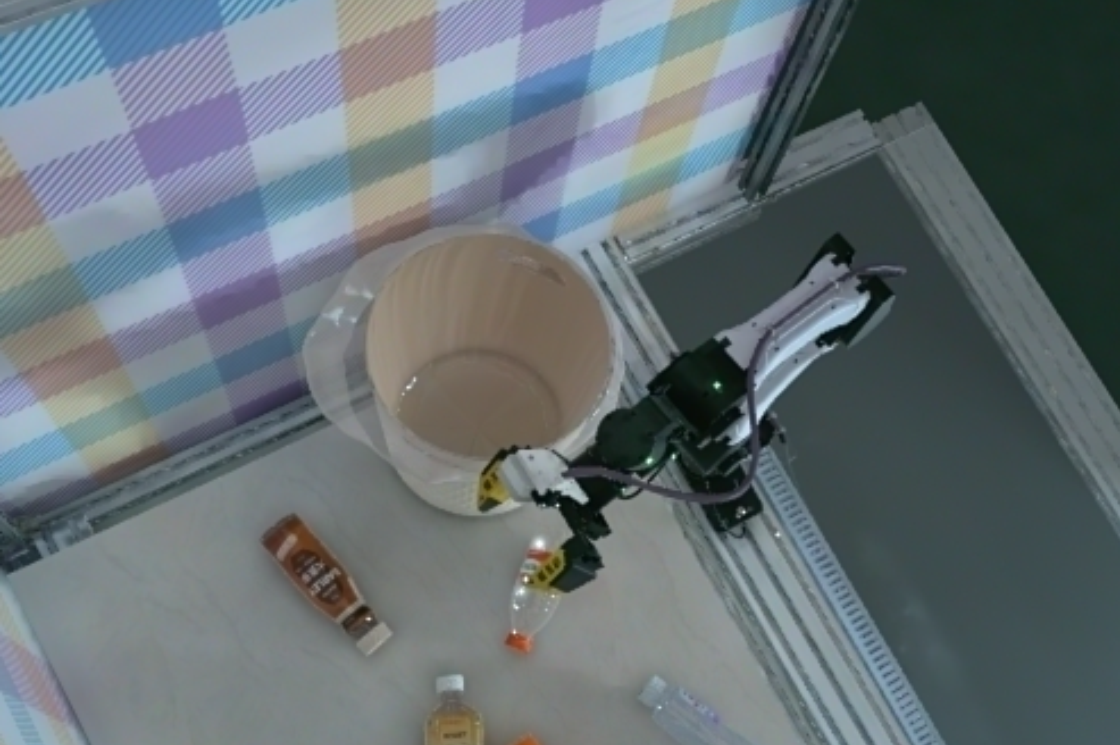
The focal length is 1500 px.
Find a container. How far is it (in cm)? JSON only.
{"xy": [432, 321], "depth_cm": 176.9}
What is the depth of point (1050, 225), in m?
3.02
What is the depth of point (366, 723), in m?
1.73
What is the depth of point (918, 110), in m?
2.14
